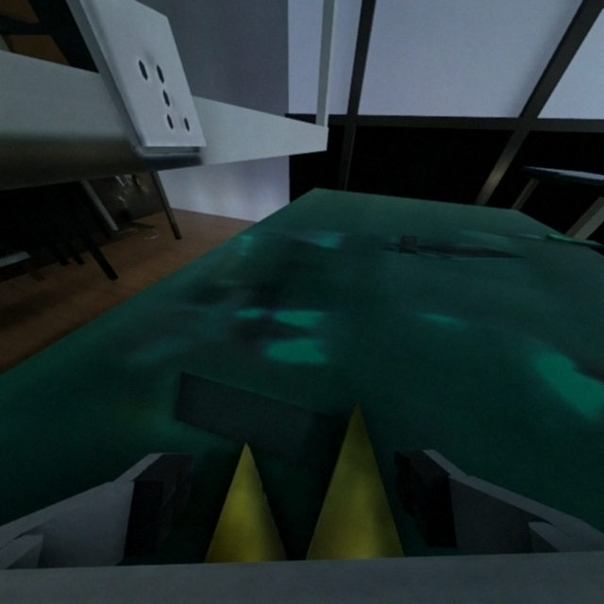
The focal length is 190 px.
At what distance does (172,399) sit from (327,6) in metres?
0.928

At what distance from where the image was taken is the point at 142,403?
11.0 centimetres

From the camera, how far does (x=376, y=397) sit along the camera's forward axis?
118 mm

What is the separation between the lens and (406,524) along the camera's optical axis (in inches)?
3.12

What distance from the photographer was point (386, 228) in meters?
0.352

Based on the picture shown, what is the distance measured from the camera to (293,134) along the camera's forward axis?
0.446m

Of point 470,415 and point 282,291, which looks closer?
point 470,415

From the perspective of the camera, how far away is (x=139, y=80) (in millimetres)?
156

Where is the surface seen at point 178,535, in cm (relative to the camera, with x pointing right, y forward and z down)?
(-4.8, 7.5, 9.1)

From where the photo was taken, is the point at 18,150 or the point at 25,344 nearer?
the point at 18,150

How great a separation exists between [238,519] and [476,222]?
570mm

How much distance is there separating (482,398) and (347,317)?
3.93 inches

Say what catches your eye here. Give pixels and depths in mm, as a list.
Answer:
- yellow notched block [366, 511]: 72 mm

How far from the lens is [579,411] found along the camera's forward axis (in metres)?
0.117

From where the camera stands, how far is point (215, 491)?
8.4 cm

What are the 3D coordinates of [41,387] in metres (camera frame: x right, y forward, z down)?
(-0.156, 0.115, 0.051)

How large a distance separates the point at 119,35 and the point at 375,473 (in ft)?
1.040

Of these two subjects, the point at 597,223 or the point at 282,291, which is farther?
the point at 597,223
